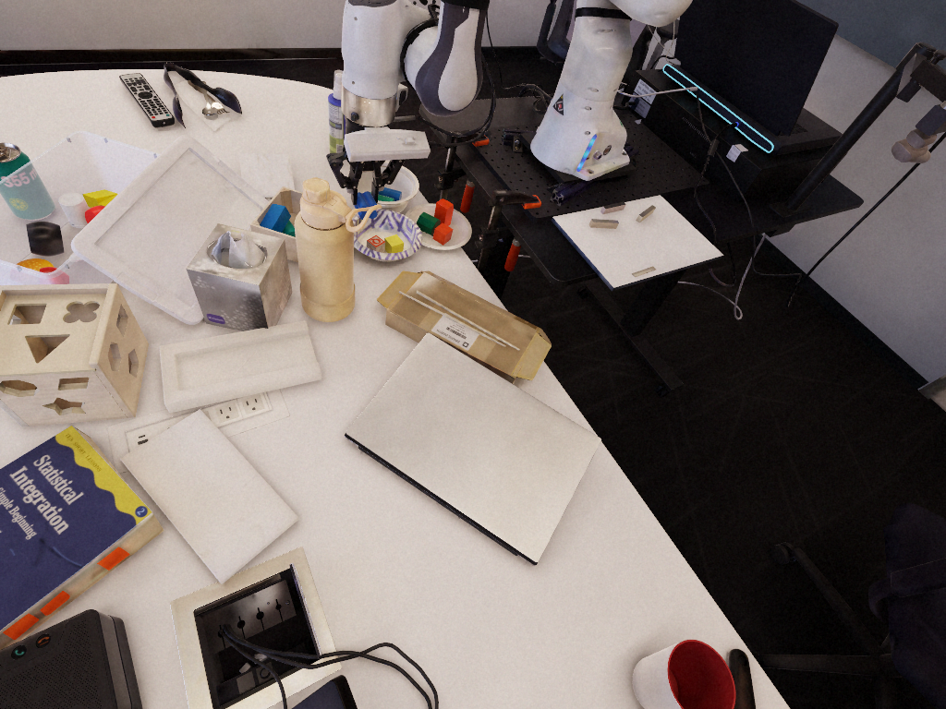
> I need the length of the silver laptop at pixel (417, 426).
34cm
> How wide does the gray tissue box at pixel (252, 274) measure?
19cm
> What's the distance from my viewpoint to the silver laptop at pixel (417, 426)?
78cm
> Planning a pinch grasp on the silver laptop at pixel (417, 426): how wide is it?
23cm
